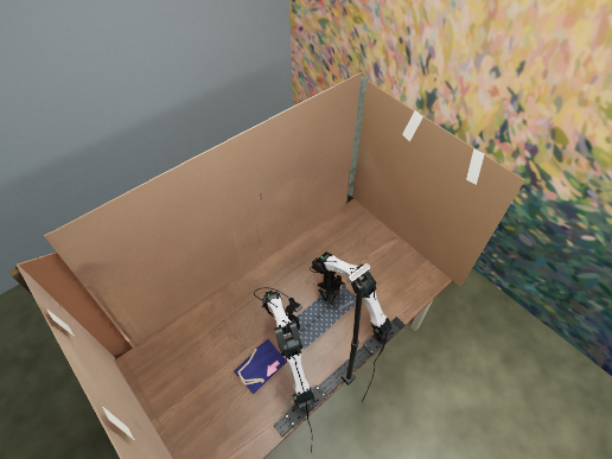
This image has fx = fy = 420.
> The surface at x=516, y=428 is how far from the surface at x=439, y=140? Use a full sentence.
The real-world distance between the surface at x=439, y=140 and the surface at x=516, y=428 is approximately 1.89 m.
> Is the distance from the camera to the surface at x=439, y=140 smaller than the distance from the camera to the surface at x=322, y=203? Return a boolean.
true
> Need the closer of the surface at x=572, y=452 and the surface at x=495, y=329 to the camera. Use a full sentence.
Of the surface at x=572, y=452 and the surface at x=495, y=329, nearest the camera position is the surface at x=572, y=452.
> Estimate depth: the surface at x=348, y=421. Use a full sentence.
Seen from the camera, the surface at x=348, y=421 lies at a depth of 2.58 m.
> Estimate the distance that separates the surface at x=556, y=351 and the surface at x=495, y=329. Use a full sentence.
The Euclidean distance from the surface at x=556, y=351 to the surface at x=495, y=329 measures 0.41 m.
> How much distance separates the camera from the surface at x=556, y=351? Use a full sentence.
In this image, the depth of the surface at x=556, y=351 is roughly 2.82 m.
